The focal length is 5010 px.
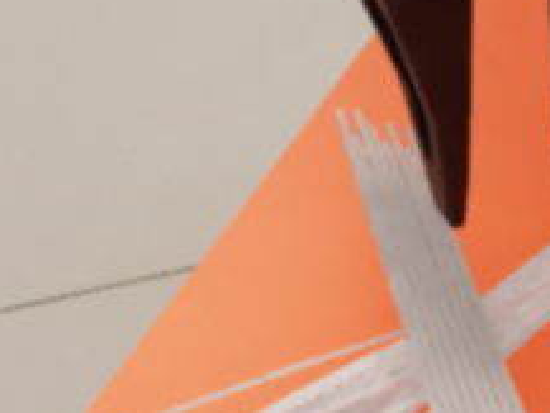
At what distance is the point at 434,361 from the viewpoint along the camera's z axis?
3.960 ft

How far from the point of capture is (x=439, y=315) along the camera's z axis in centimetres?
121.8

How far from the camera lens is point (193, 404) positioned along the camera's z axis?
46.71 inches

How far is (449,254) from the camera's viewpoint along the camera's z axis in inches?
48.53
